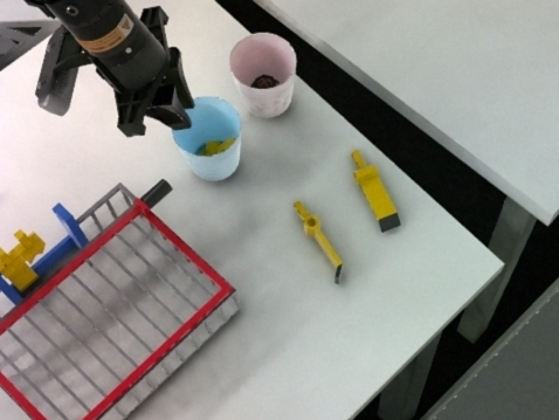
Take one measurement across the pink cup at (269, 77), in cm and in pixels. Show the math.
Physical span ≈ 9.8 cm
Edges: (251, 35), (284, 112)
Span in pixels = sqrt((284 - 251)^2 + (112 - 35)^2) = 84 px
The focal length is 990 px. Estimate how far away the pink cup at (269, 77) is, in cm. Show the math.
Distance = focal length * physical span / span in pixels = 990 * 9.8 / 84 = 115.5 cm
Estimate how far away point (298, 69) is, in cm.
207.8
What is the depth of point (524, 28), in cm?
125.8
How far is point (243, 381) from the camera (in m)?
1.065
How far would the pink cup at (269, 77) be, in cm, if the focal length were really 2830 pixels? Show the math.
Distance = focal length * physical span / span in pixels = 2830 * 9.8 / 84 = 330.2 cm
